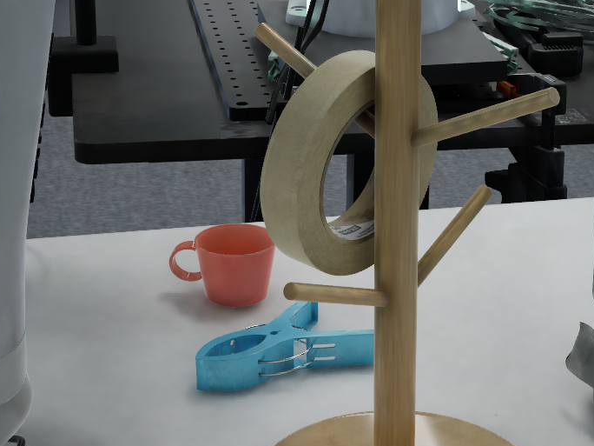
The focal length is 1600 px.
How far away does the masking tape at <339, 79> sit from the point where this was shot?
792 mm
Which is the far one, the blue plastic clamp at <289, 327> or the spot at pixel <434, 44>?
the spot at pixel <434, 44>
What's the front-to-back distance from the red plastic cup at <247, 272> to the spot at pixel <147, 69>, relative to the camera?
469 mm
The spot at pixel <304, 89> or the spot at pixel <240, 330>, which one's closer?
the spot at pixel <304, 89>
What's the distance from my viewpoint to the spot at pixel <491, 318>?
1101 mm
